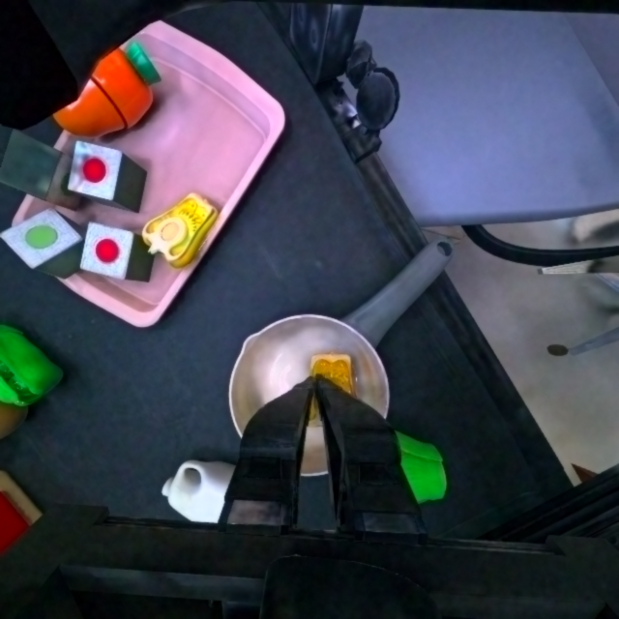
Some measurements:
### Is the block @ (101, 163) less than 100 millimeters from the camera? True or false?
false

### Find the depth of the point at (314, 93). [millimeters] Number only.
158

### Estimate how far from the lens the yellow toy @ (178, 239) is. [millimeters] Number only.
144

